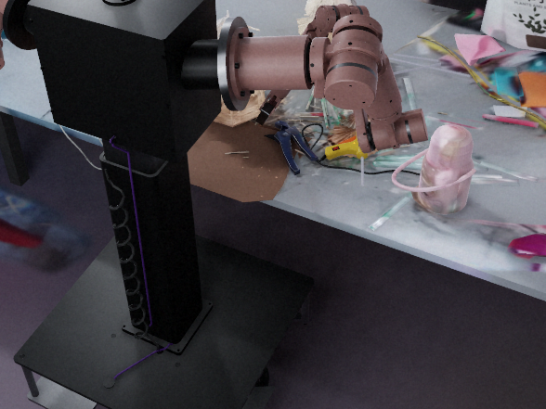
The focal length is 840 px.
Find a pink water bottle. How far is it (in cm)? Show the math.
Position in the image: (431, 194)
Edges: (396, 168), (468, 190)
Apparent size = sqrt((468 - 396)^2 + (190 - 168)^2) = 75 px
Physical size ≈ 16.9 cm
Depth = focal length * physical size / apparent size = 840 * 16.9 / 75 = 189.3 cm
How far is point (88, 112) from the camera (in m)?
1.609
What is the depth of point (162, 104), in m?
1.484
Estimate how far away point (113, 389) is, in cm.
198.4
